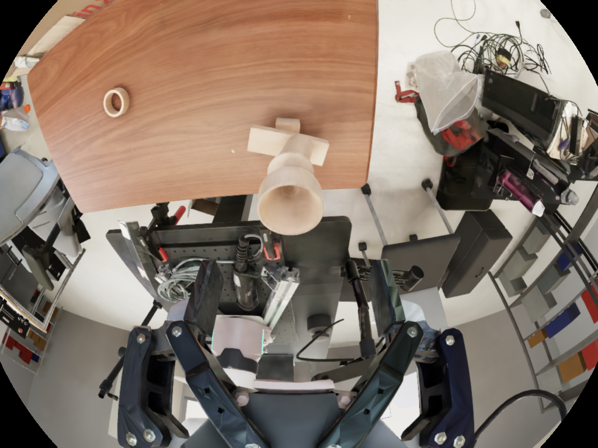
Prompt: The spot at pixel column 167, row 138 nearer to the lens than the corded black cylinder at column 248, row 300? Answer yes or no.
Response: Yes

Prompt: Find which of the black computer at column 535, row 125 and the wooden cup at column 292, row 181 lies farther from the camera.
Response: In this photo, of the black computer at column 535, row 125 and the wooden cup at column 292, row 181, the more distant one is the black computer.

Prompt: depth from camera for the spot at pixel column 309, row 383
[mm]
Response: The spot at pixel column 309, row 383 appears at a camera distance of 70mm.

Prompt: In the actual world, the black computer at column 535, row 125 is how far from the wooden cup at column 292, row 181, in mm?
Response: The black computer at column 535, row 125 and the wooden cup at column 292, row 181 are 1127mm apart.

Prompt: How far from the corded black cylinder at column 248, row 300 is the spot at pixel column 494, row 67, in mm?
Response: The distance separating the spot at pixel column 494, row 67 and the corded black cylinder at column 248, row 300 is roughly 1552mm.

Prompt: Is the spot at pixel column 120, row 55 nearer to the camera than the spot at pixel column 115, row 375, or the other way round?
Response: Checking the spot at pixel column 115, row 375 against the spot at pixel column 120, row 55, the one with less depth is the spot at pixel column 120, row 55.

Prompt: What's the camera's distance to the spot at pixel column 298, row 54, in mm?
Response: The spot at pixel column 298, row 54 has a depth from the camera of 209mm.

